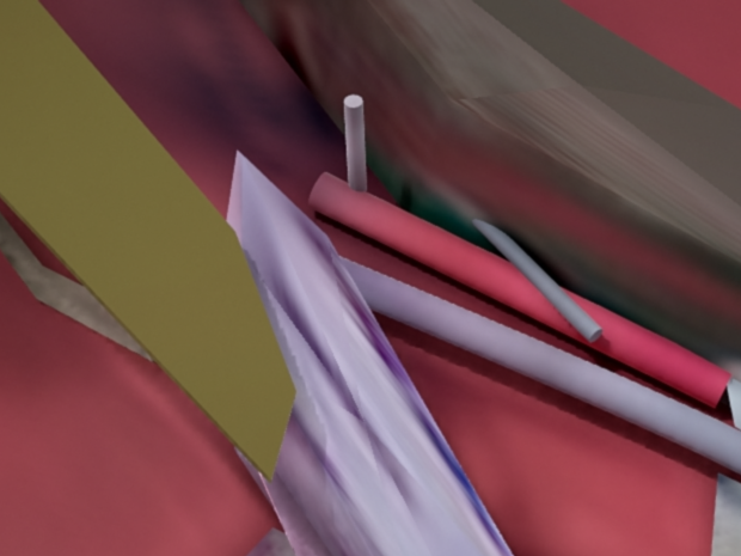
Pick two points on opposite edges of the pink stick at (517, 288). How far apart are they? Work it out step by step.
Physical size ≈ 15.1 cm
Endpoints: (313, 187), (724, 390)
Size in the image = √((724 - 313)² + (390 - 187)²) = 458 px
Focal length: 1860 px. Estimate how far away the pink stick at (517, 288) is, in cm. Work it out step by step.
Depth = focal length · physical size / size in the image = 1860 · 15.1 / 458 = 61.3 cm
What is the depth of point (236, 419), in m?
0.490
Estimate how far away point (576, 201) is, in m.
0.587
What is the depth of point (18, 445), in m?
0.548
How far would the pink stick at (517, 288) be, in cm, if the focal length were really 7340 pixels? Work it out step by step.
Depth = focal length · physical size / size in the image = 7340 · 15.1 / 458 = 242.0 cm
